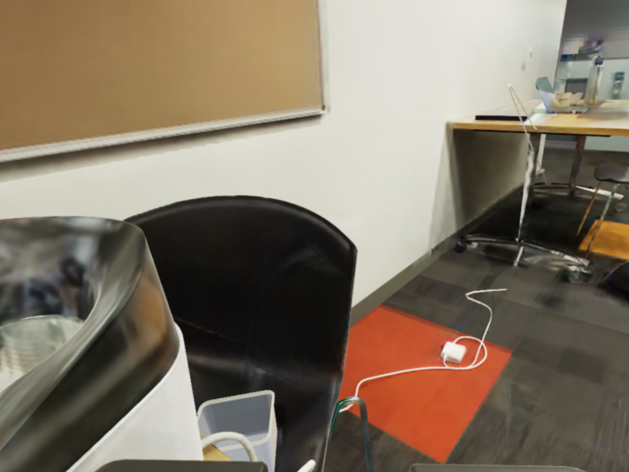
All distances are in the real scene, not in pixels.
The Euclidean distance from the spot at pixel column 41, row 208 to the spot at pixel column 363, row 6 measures 1.18 metres.
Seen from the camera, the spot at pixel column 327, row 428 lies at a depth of 0.70 metres.
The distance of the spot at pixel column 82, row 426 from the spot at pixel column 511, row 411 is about 1.47 metres.
